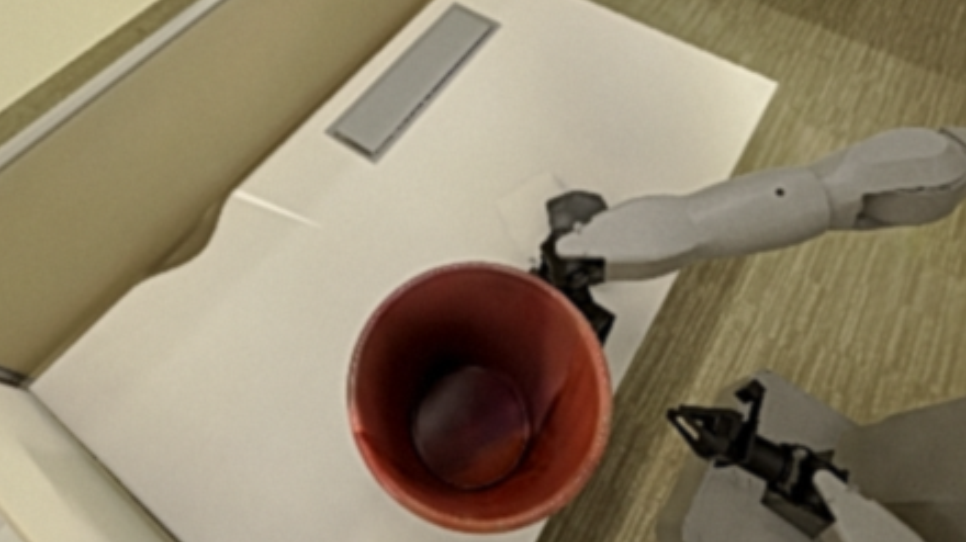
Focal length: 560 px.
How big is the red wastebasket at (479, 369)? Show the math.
Actual span ≈ 30.3 cm
Edge pixels: (479, 261), (479, 535)
Span in pixels = 535 - 261 = 274 px
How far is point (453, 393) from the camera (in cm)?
91.2
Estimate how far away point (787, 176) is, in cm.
69.8
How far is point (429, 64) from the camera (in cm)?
128.5
